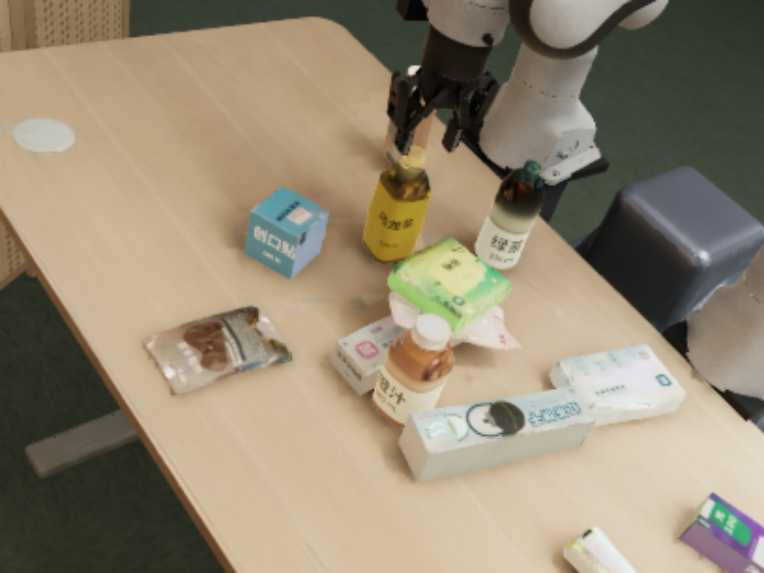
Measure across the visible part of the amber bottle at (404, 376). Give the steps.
Real span ~ 7.1 cm
Edge pixels: (382, 366), (439, 392)
Span in the image = sqrt((439 - 382)**2 + (392 - 366)**2) = 63 px
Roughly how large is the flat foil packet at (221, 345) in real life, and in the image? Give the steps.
Real span ~ 13.9 cm
Edge pixels: (159, 364), (275, 330)
Span in the image = sqrt((275 - 159)**2 + (364 - 330)**2) = 121 px
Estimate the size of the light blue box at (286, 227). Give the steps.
Real span ~ 9.8 cm
Edge pixels: (266, 265), (303, 198)
Span in the image = sqrt((303 - 266)**2 + (265 - 198)**2) = 77 px
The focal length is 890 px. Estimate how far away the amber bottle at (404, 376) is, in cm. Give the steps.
Distance from the camera = focal length * real span / span in the image = 890 * 7.1 / 63 = 100.3 cm
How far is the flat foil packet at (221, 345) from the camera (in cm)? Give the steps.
Distance from the camera = focal length * real span / span in the image = 890 * 13.9 / 121 = 102.2 cm
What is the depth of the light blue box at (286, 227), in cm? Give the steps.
Distance from the camera = focal length * real span / span in the image = 890 * 9.8 / 77 = 113.3 cm
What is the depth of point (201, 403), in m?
0.981
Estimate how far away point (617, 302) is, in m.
1.302
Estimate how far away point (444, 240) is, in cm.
114.7
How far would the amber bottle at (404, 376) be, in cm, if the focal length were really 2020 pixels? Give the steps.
Distance from the camera = focal length * real span / span in the image = 2020 * 7.1 / 63 = 227.7 cm
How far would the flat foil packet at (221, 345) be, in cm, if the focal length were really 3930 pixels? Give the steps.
Distance from the camera = focal length * real span / span in the image = 3930 * 13.9 / 121 = 451.5 cm
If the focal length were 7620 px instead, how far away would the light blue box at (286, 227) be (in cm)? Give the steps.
Distance from the camera = focal length * real span / span in the image = 7620 * 9.8 / 77 = 969.8 cm
